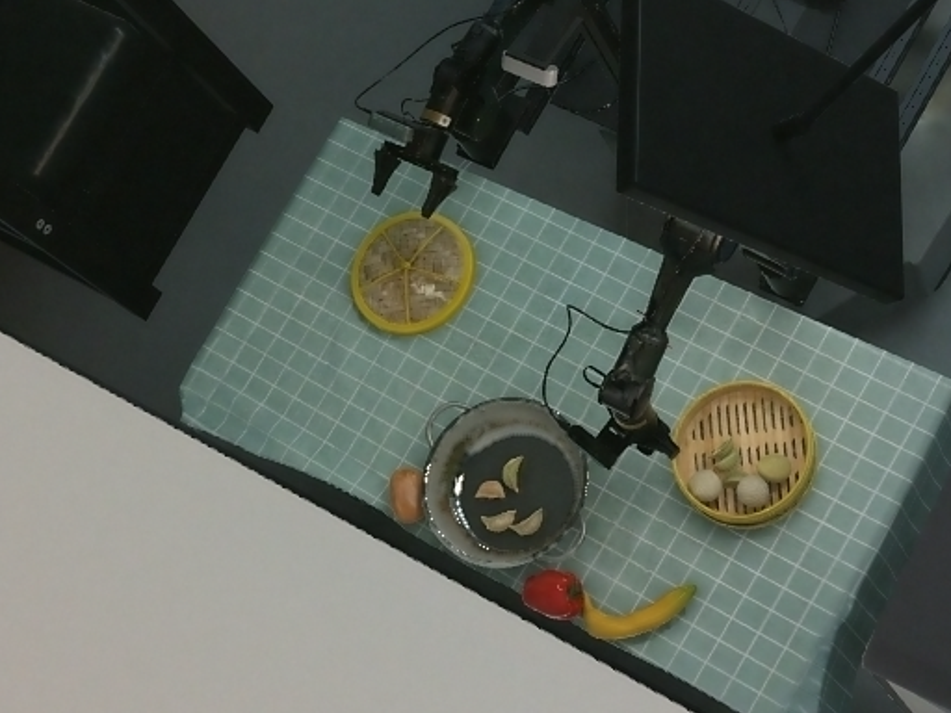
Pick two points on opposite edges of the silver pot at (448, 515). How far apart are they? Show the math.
Actual size ≈ 27.7 cm
Edges: (505, 397), (505, 568)
Size in pixels = 568 − 397 = 171 px
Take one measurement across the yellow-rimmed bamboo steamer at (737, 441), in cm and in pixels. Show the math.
Actual size ≈ 23.1 cm
Edges: (711, 388), (778, 521)
Size in pixels = √((778 − 711)² + (521 − 388)²) = 149 px
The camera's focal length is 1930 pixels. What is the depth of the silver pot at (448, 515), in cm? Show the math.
Depth = focal length × actual size / size in pixels = 1930 × 27.7 / 171 = 312.6 cm
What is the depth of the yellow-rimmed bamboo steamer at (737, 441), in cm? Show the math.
Depth = focal length × actual size / size in pixels = 1930 × 23.1 / 149 = 299.2 cm
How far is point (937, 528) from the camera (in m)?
2.16
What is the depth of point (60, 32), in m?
4.02
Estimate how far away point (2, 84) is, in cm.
402.6
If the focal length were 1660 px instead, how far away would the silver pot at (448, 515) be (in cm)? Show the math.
Depth = focal length × actual size / size in pixels = 1660 × 27.7 / 171 = 268.9 cm
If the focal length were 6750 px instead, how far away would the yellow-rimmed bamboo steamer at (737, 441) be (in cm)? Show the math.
Depth = focal length × actual size / size in pixels = 6750 × 23.1 / 149 = 1046.5 cm
